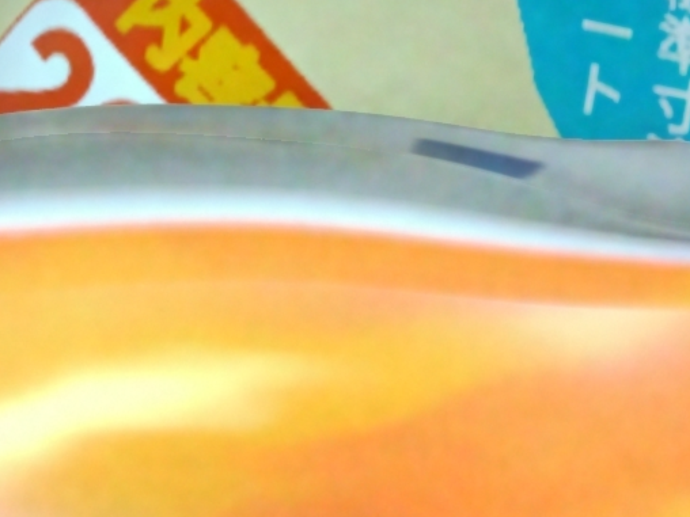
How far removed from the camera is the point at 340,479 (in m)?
0.072

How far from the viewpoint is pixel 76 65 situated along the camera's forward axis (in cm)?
15.1

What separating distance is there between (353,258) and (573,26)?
0.085 meters

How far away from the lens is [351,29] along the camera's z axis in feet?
0.479

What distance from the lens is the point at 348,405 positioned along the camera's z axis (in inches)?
2.78

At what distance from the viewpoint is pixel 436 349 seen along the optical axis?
0.228 feet

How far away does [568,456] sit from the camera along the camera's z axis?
72 millimetres

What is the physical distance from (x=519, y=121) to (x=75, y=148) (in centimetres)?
8.1

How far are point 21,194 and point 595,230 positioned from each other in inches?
1.08

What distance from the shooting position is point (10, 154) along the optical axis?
0.236ft

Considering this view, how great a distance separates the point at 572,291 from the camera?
2.66 inches

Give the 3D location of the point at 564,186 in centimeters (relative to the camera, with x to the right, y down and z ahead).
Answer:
(1.2, -0.4, 8.1)

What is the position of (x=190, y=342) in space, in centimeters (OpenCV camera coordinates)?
(-0.7, 0.4, 6.9)

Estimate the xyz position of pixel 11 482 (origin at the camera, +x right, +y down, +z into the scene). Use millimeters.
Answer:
(-17, 11, 71)

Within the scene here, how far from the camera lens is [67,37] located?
0.496 feet
